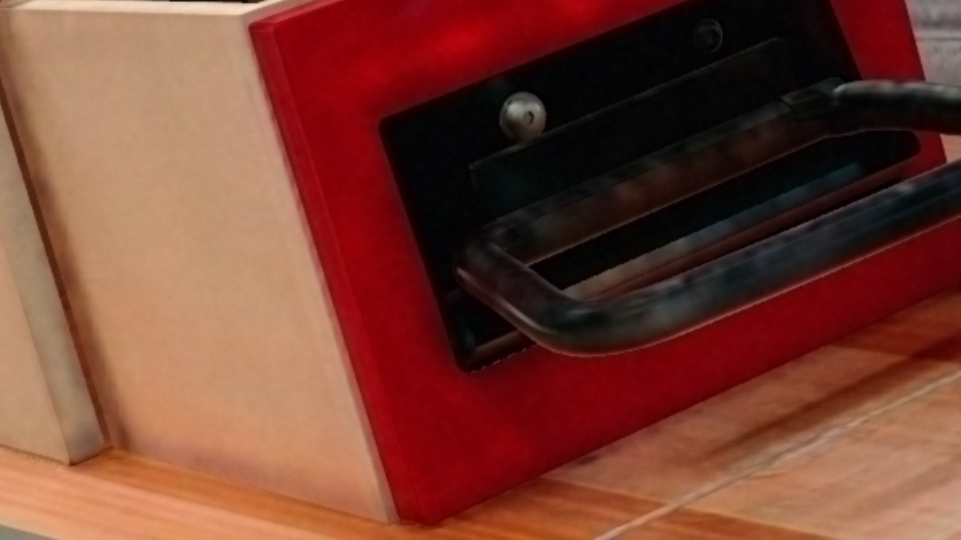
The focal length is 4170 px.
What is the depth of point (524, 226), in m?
0.671
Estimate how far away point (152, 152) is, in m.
0.718
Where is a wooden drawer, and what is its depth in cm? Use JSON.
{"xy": [447, 265], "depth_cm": 67.4}
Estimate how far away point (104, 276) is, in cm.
75.7
